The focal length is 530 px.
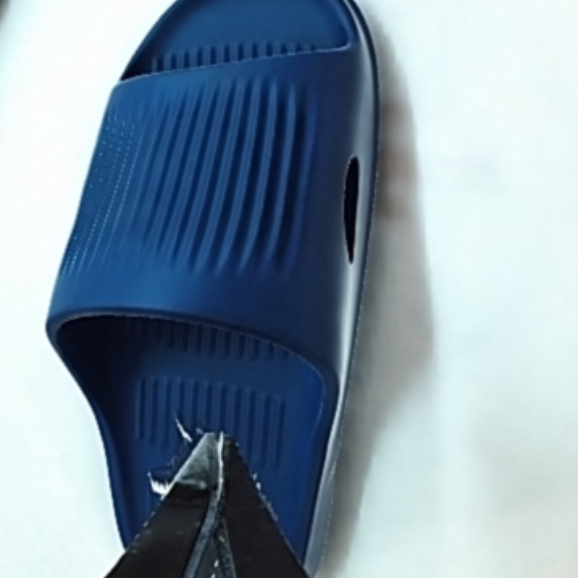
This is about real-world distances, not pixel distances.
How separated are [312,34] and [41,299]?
0.180 m

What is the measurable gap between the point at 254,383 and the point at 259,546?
126 millimetres

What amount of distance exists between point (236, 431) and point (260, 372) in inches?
1.03

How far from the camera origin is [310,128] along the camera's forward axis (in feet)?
0.515

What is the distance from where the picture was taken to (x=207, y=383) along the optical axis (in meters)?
0.205

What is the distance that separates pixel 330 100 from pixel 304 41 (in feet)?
0.139

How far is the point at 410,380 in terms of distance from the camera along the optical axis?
204 millimetres

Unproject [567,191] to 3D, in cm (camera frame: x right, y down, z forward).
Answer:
(10.8, -3.5, 18.4)

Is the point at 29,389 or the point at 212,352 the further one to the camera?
the point at 29,389

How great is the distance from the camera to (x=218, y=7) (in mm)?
189

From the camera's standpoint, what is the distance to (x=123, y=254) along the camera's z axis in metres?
0.147

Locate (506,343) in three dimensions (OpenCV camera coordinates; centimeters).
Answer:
(8.4, 2.2, 19.4)

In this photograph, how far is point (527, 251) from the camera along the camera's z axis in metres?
0.190

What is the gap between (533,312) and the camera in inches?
7.50

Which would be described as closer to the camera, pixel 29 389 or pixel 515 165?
pixel 515 165

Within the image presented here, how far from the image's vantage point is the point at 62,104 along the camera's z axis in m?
0.239

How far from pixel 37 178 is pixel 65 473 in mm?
154

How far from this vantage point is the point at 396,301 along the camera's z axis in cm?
20.4

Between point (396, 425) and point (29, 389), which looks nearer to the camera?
point (396, 425)

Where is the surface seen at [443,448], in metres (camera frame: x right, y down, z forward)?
(0.062, 0.064, 0.202)

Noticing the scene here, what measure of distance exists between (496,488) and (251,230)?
14.7cm
